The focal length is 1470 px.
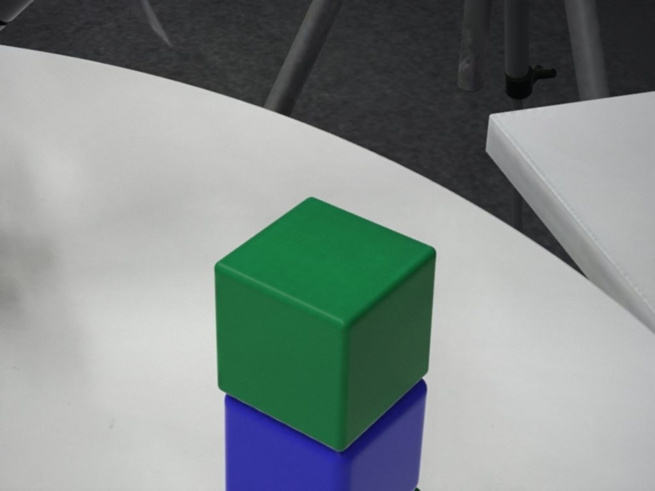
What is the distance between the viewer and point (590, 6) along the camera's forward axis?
3.732ft

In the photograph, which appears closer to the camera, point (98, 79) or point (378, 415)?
point (378, 415)

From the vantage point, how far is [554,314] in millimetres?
755

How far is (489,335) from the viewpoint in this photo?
2.423ft

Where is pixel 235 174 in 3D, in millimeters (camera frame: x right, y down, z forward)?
(-54, -41, 856)

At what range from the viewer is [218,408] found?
2.252 ft

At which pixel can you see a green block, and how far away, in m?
(346, 315), 0.420 m

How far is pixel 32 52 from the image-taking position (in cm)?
97.4

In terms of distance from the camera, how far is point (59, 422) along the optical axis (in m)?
0.68

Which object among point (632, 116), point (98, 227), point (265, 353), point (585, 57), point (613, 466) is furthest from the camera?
point (585, 57)

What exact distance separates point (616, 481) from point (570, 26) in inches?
22.35

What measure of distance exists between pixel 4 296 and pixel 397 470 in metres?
0.33

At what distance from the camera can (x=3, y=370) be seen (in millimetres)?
704

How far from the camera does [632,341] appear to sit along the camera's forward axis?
0.74 metres

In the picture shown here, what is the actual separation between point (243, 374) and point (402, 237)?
0.07 metres

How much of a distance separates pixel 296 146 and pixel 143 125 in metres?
0.10

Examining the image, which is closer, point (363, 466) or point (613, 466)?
point (363, 466)

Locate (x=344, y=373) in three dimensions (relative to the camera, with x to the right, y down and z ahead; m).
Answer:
(0.005, 0.037, 0.427)
